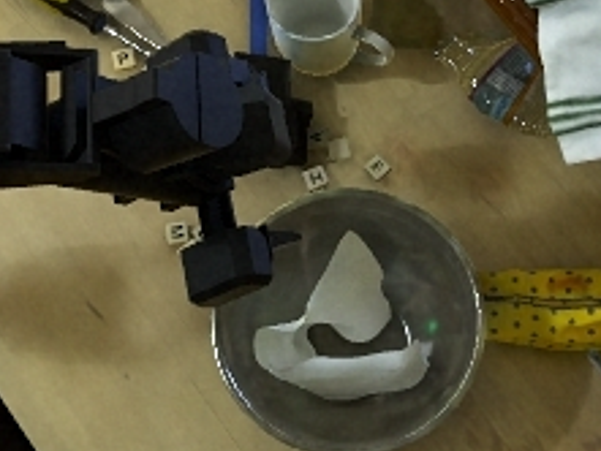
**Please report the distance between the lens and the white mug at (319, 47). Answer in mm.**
Maybe 1026 mm.

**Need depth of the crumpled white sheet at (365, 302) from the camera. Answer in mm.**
Looks like 997 mm.

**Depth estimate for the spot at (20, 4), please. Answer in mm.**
Somewhere near 1151 mm.

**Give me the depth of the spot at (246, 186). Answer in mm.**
Roughly 1086 mm from the viewpoint.

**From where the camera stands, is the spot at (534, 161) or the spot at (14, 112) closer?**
Going with the spot at (14, 112).

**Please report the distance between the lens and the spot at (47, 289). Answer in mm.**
The depth is 1071 mm.

